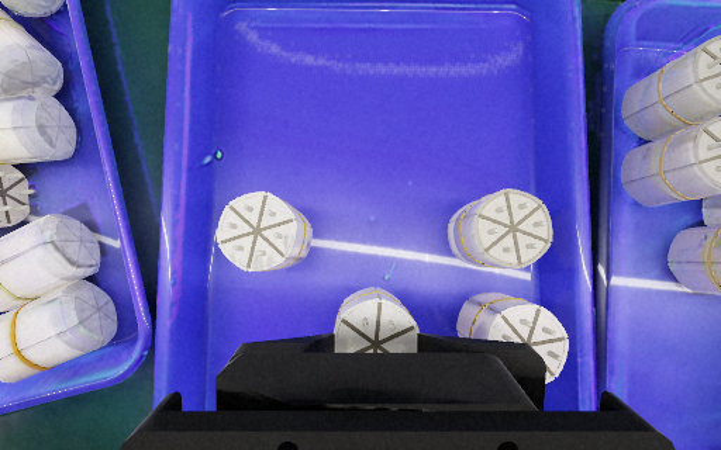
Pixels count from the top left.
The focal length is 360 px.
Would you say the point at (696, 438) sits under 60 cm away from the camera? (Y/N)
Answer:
Y
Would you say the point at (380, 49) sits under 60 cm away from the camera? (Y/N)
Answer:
Y
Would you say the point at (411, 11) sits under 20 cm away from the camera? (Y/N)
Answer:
N
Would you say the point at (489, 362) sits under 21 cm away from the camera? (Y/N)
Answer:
Y
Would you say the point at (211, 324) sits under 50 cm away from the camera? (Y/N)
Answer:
Y
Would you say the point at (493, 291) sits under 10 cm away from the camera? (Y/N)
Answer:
N
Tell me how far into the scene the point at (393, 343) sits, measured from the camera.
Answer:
approximately 16.0 cm
